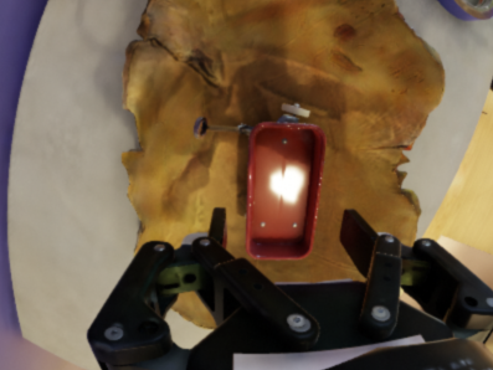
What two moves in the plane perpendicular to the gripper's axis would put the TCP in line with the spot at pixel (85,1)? 16.1 cm left / 16.4 cm up.
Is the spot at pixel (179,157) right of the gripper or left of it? Left.
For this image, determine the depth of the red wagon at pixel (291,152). About 19.7 cm.
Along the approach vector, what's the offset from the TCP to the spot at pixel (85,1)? About 7.4 cm.
